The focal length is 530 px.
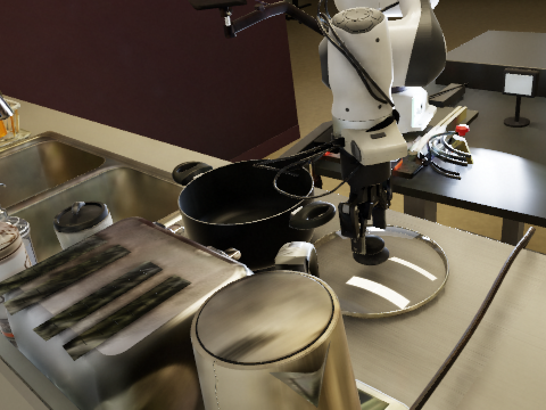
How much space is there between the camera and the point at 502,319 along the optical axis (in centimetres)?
73.6

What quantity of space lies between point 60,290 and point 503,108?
139.0 centimetres

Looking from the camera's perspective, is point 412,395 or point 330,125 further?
point 330,125

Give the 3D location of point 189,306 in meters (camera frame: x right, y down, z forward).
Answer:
(-0.091, 0.111, 0.587)

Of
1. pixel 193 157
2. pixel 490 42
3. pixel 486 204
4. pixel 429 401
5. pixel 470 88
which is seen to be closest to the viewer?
pixel 429 401

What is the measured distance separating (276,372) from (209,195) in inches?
27.60

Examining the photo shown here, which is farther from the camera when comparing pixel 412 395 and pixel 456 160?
pixel 456 160

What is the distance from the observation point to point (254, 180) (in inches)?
42.80

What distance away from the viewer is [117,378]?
0.529 metres

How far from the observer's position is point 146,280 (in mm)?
642

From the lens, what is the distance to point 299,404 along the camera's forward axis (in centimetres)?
40.9

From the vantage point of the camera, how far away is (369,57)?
26.40 inches

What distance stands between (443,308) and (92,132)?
1.269 metres

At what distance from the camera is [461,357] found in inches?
27.11

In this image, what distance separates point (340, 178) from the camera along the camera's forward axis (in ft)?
4.485

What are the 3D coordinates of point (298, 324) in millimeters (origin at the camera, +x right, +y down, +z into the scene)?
(20, 94, 420)

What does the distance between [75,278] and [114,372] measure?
0.595 feet
